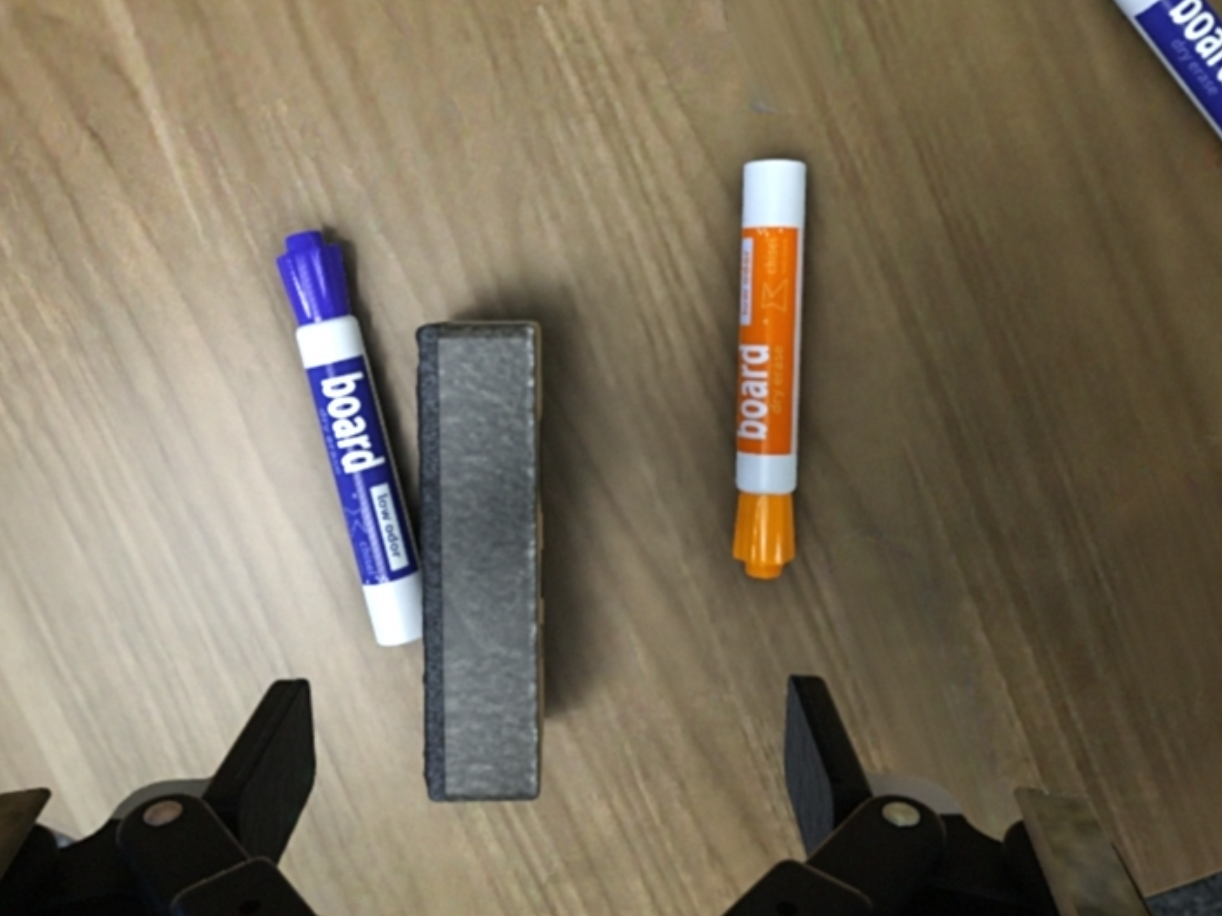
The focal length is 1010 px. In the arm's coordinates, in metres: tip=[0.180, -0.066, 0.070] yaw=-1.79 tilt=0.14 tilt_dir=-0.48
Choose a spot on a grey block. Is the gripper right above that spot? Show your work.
Grey block: at (468, 520)
Spot straight below the gripper: (556, 550)
Offset right in the picture: about -0.022 m
Offset up in the picture: about 0.021 m
Picture right, in the arm's axes = (cos(yaw), sin(yaw)) = (cos(-1.79), sin(-1.79)) = (-0.217, -0.976)
Picture up, in the arm's axes = (-sin(yaw), cos(yaw)) = (0.976, -0.217)
Move = offset right * picture right + offset up * picture up = -0.022 * (-0.217, -0.976) + 0.021 * (0.976, -0.217) = (0.025, 0.017) m
Goal = tip + move = (0.180, -0.066) + (0.025, 0.017) = (0.205, -0.049) m
Distance to move = sqrt(0.025^2 + 0.017^2) = 0.030 m
Lined up (within 0.02 m)? 0.030 >= 0.02, so no
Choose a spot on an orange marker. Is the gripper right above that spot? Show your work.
Orange marker: at (769, 362)
Spot straight below the gripper: (556, 550)
Offset right in the picture: about 0.060 m
Offset up in the picture: about 0.058 m
Picture right, in the arm's axes = (cos(yaw), sin(yaw)) = (cos(-1.79), sin(-1.79)) = (-0.217, -0.976)
Picture up, in the arm's axes = (-sin(yaw), cos(yaw)) = (0.976, -0.217)
Move = offset right * picture right + offset up * picture up = 0.060 * (-0.217, -0.976) + 0.058 * (0.976, -0.217) = (0.044, -0.071) m
Goal = tip + move = (0.180, -0.066) + (0.044, -0.071) = (0.224, -0.137) m
Distance to move = sqrt(0.044^2 + (-0.071)^2) = 0.084 m
Lined up (within 0.02 m)? 0.084 >= 0.02, so no
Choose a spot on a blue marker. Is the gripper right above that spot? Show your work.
Blue marker: at (386, 591)
Spot straight below the gripper: (556, 550)
Offset right in the picture: about -0.049 m
Offset up in the picture: about -0.007 m
Picture right, in the arm's axes = (cos(yaw), sin(yaw)) = (cos(-1.79), sin(-1.79)) = (-0.217, -0.976)
Picture up, in the arm's axes = (-sin(yaw), cos(yaw)) = (0.976, -0.217)
Move = offset right * picture right + offset up * picture up = -0.049 * (-0.217, -0.976) + (-0.007) * (0.976, -0.217) = (0.004, 0.049) m
Goal = tip + move = (0.180, -0.066) + (0.004, 0.049) = (0.184, -0.017) m
Distance to move = sqrt(0.004^2 + 0.049^2) = 0.049 m
Lined up (within 0.02 m)? 0.049 >= 0.02, so no
